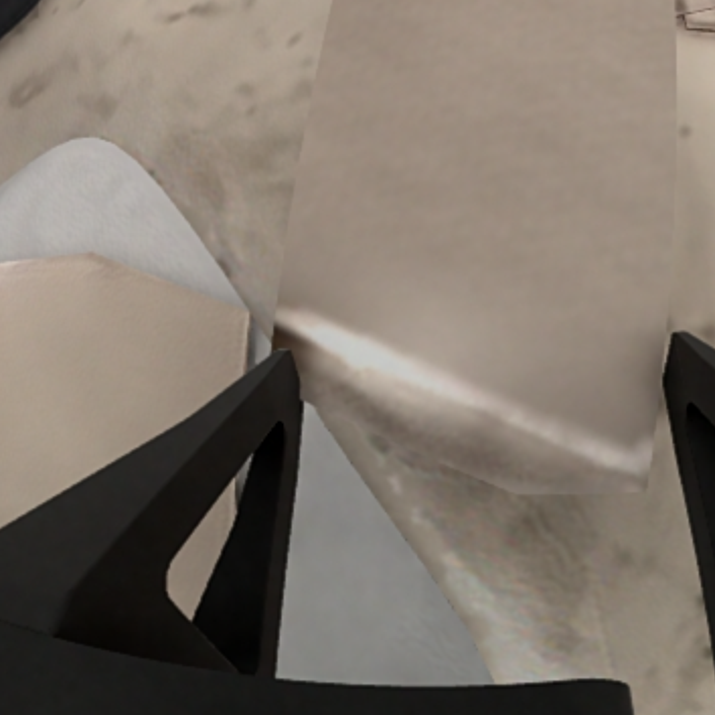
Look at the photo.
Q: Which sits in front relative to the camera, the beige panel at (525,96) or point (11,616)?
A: Point (11,616).
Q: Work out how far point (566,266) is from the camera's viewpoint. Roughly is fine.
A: 5in.
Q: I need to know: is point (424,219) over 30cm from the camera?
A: Nope.
